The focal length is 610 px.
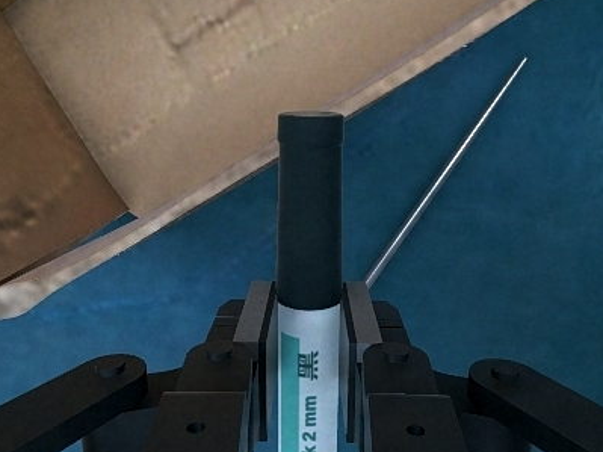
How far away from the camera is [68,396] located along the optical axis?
98 mm

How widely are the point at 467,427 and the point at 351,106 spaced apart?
9.1 centimetres

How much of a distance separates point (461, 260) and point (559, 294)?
0.053 m

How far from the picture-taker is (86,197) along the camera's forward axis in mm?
280

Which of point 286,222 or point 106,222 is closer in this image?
point 286,222

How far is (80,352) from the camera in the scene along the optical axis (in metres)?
0.334

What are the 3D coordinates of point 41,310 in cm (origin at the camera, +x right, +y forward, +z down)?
(-14.0, 32.9, 4.5)

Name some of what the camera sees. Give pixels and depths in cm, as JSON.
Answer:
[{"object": "white marker", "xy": [296, 384], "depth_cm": 14.7}, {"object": "thin metal rod", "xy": [446, 171], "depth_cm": 29.1}]

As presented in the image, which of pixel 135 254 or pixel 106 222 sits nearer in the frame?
pixel 106 222

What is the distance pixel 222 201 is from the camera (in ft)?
1.008

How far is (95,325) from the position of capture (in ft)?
1.080

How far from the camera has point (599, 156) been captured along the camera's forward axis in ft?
0.949

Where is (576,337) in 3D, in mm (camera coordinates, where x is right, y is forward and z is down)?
(142, 313, 57)

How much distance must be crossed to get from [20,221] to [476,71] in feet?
0.689

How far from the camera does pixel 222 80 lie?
28.7 cm

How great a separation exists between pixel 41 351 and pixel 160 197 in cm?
11.5

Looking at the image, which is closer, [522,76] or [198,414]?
[198,414]

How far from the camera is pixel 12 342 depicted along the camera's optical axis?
335 mm
